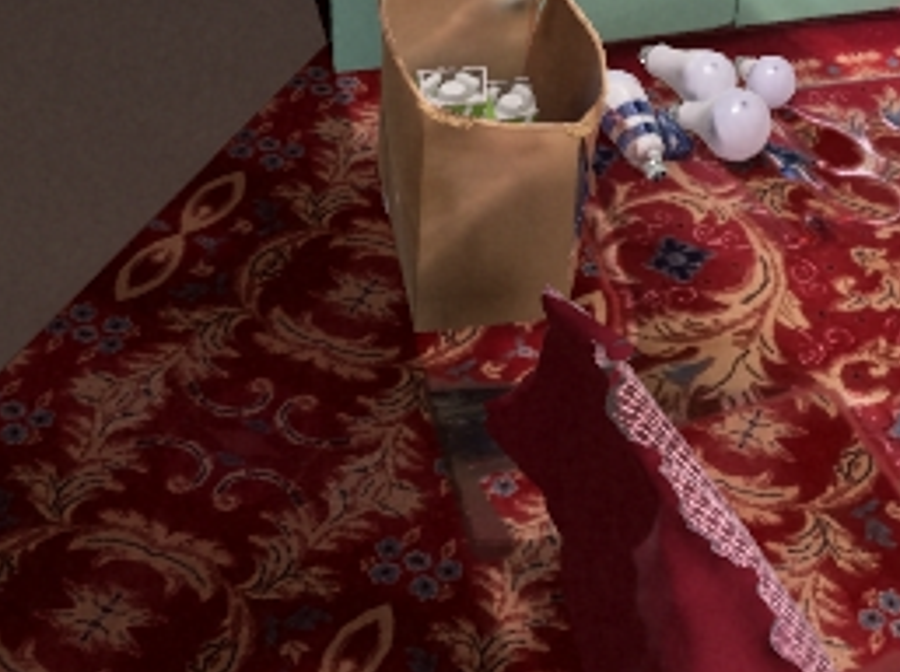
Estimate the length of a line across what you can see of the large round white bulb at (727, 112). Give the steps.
Physical size ≈ 7.5 cm
Opposite edges: (704, 143), (745, 91)
Size in the image = √((745 - 704)² + (143 - 91)²) = 66 px
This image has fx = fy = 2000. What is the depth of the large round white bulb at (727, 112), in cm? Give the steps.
Distance = focal length × physical size / size in the image = 2000 × 7.5 / 66 = 227.3 cm
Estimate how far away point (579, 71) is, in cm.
206.5
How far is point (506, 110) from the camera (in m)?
2.152
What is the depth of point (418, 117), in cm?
191.1
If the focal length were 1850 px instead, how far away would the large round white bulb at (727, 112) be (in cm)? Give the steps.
Distance = focal length × physical size / size in the image = 1850 × 7.5 / 66 = 210.2 cm
